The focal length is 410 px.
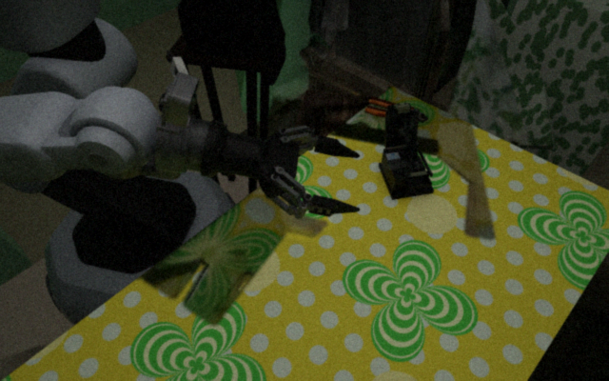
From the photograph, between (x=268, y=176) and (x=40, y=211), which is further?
(x=40, y=211)

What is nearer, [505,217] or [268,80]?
[505,217]

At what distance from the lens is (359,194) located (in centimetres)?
73.0

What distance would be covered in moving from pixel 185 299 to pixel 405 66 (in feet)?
4.020

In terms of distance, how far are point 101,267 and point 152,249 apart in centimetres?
13.4

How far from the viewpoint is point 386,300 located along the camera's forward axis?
60.4 centimetres

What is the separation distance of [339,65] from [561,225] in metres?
1.220

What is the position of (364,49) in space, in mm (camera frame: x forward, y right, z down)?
(1601, 235, -550)

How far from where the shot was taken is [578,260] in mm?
638

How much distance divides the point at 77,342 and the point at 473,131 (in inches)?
30.53

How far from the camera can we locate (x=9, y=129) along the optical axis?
45.6 cm

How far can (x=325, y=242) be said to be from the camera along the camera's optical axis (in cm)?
66.9

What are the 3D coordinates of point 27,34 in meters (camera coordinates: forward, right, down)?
(0.608, -0.410, -0.230)

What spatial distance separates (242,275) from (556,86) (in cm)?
129.8

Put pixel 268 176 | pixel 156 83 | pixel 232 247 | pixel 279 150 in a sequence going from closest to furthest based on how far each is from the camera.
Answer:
pixel 268 176, pixel 279 150, pixel 232 247, pixel 156 83

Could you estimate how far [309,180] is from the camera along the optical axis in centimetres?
75.4

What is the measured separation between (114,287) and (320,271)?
2.177 feet

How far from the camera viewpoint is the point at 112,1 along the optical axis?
7.460 ft

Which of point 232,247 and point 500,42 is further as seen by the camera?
point 500,42

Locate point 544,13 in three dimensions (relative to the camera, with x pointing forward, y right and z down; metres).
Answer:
(1.285, 0.751, -0.552)

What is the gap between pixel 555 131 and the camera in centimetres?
147.7

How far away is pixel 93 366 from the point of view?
554mm

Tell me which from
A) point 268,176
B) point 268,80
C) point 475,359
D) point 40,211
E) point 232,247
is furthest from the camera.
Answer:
point 40,211
